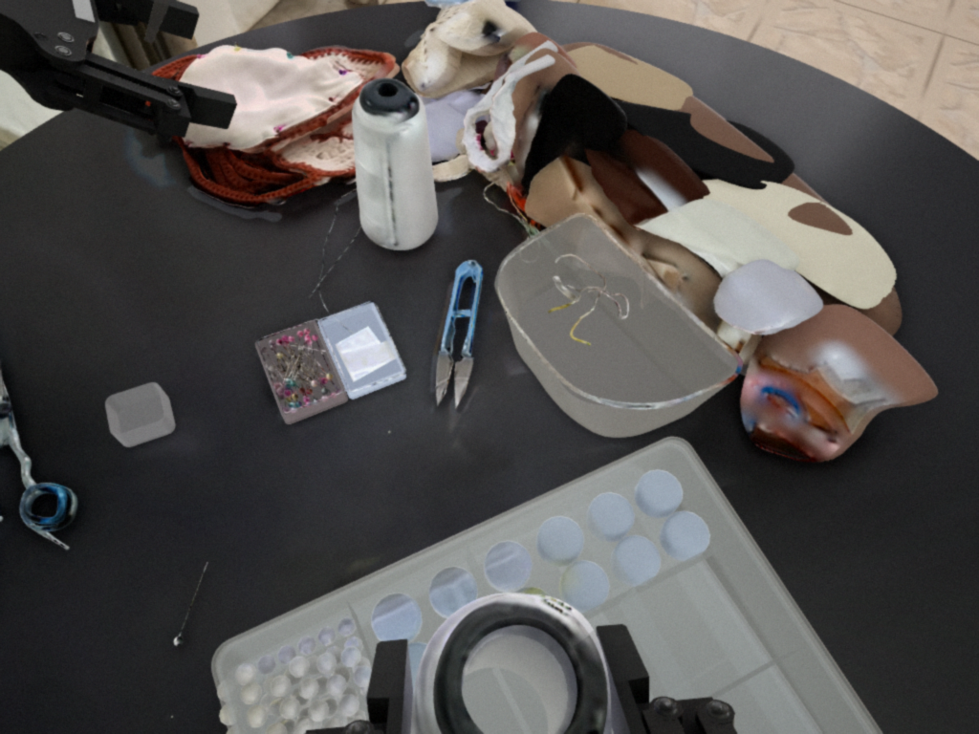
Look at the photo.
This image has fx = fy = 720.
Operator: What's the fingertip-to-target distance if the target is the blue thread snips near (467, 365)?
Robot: 0.272 m
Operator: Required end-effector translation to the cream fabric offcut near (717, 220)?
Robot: 0.145 m to the right, 0.084 m up, 0.269 m forward
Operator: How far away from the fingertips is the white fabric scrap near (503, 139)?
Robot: 0.352 m
